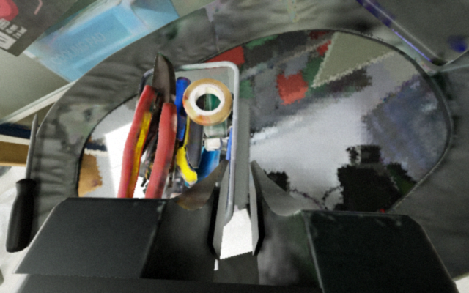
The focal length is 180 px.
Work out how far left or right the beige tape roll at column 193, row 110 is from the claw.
left 46 millimeters

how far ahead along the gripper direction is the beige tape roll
59 millimeters

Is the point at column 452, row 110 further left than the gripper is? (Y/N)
N

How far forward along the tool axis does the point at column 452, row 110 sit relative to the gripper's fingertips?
69 millimeters

